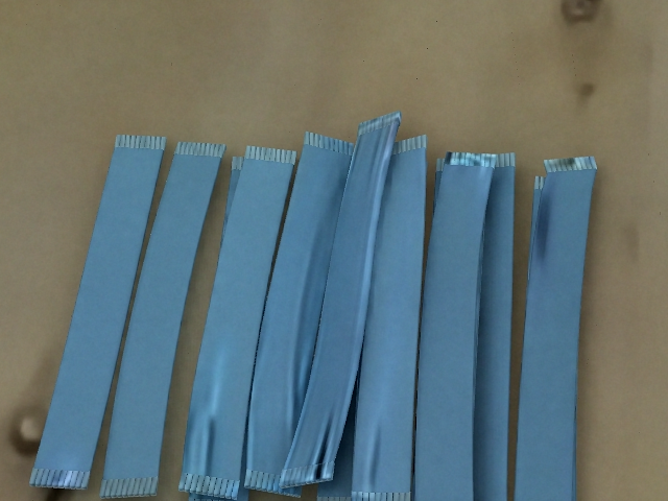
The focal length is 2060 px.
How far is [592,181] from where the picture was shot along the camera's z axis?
41.7 cm

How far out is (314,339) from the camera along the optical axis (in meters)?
0.392

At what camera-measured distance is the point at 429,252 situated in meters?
0.400

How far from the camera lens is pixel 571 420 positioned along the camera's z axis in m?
0.379

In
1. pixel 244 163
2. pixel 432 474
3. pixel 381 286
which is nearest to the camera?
pixel 432 474

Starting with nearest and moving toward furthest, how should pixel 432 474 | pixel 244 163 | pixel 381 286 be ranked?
pixel 432 474 → pixel 381 286 → pixel 244 163

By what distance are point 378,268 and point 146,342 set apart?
47mm

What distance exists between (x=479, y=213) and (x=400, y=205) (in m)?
0.016

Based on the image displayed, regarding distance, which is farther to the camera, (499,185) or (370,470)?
(499,185)

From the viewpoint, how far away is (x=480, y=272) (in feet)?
1.307

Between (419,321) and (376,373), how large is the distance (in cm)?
1.4

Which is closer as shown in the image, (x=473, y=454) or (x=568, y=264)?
(x=473, y=454)

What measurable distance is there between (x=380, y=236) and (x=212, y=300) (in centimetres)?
3.5

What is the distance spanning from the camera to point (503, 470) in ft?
1.220

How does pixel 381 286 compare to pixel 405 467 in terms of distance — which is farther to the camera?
pixel 381 286

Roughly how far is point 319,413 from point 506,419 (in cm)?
3.4

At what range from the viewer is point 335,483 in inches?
14.62

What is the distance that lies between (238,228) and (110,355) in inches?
1.50

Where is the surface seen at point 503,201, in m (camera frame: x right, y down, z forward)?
(0.034, -0.010, 0.413)

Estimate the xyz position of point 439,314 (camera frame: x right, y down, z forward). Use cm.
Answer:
(2.0, 1.2, 38.9)

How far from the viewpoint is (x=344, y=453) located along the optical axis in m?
0.376

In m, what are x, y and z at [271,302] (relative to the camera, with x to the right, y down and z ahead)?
(-0.012, 0.010, 0.396)

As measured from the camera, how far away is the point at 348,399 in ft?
1.231
